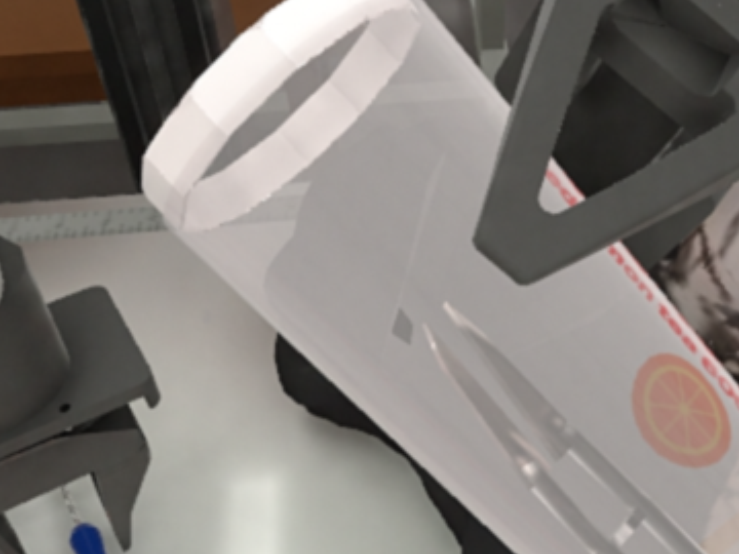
**Question:** Which one is less deep in the scene, the spot at (298, 27) or the spot at (111, 399)?
**Answer:** The spot at (298, 27)

**Question:** Which one is less deep in the scene, the translucent plastic container at (327, 136) or the spot at (62, 239)?
**Answer:** The translucent plastic container at (327, 136)

**Question:** Which one is less deep in the scene, the spot at (70, 288) or the spot at (83, 146)?
**Answer:** The spot at (70, 288)

